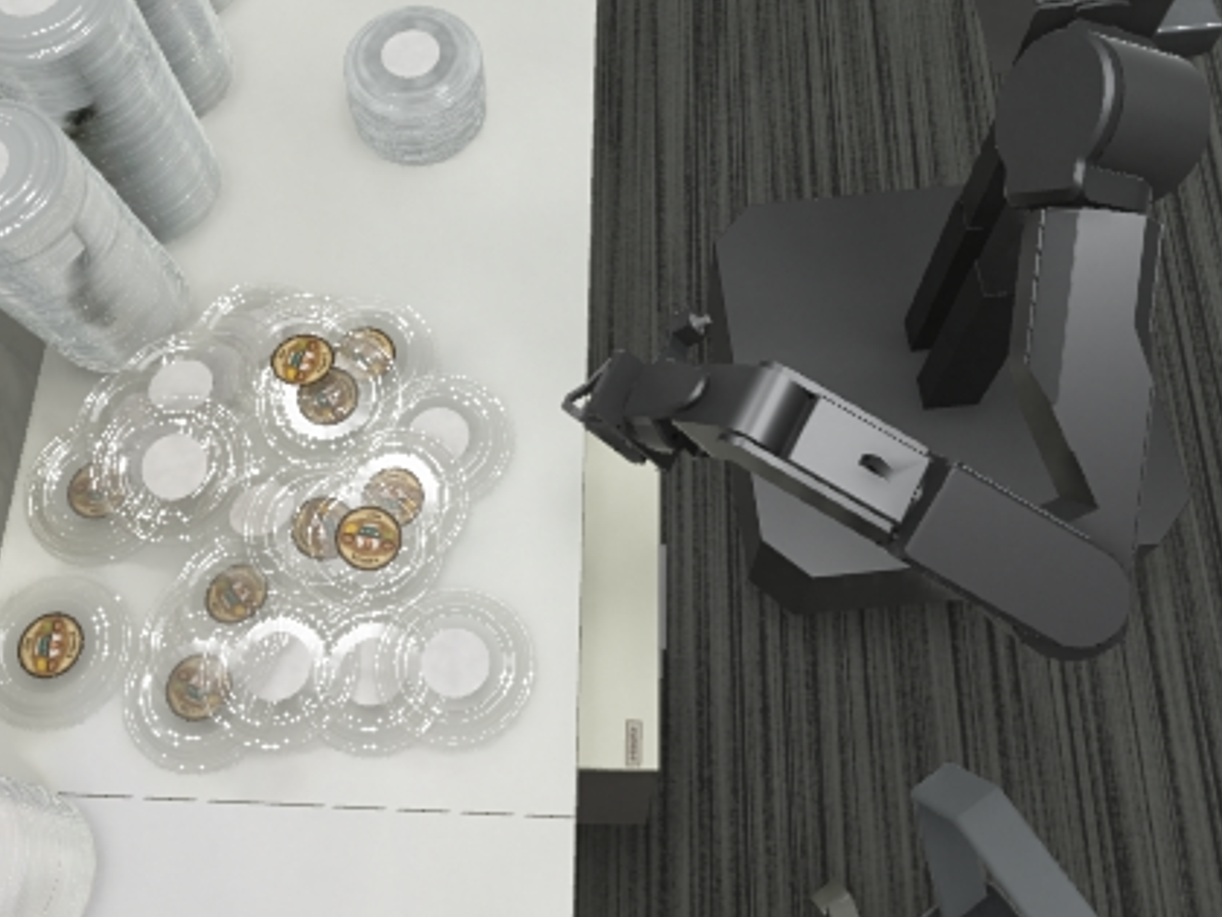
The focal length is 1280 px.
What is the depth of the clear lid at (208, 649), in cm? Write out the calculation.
Physical span ~ 12.8 cm
Opposite edges: (188, 719), (229, 582)
Span in the image = sqrt((229 - 188)**2 + (719 - 582)**2) = 143 px
Distance = focal length * physical span / span in the image = 1280 * 12.8 / 143 = 114.6 cm
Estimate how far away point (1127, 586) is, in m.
0.938
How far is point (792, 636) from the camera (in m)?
1.968
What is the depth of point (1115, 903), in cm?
179.1
